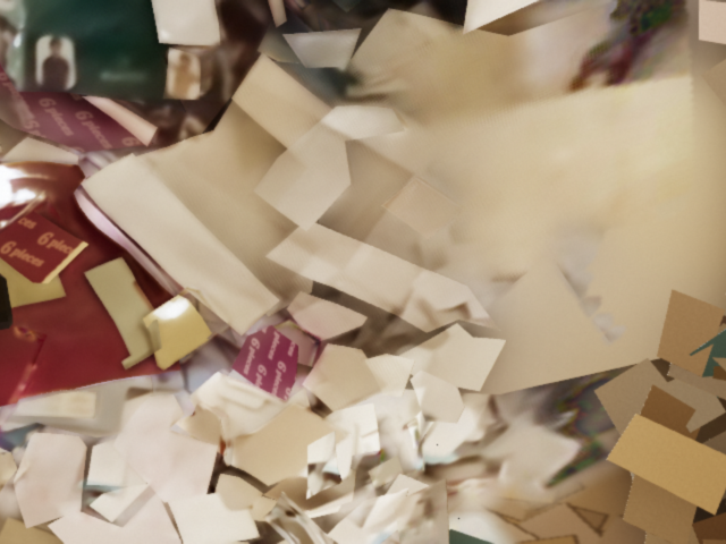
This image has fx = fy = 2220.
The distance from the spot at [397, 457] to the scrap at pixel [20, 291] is 0.5 meters.
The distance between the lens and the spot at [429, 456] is 2.6 meters.
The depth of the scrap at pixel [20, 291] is 2.6 meters.
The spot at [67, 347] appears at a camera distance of 2.6 meters.
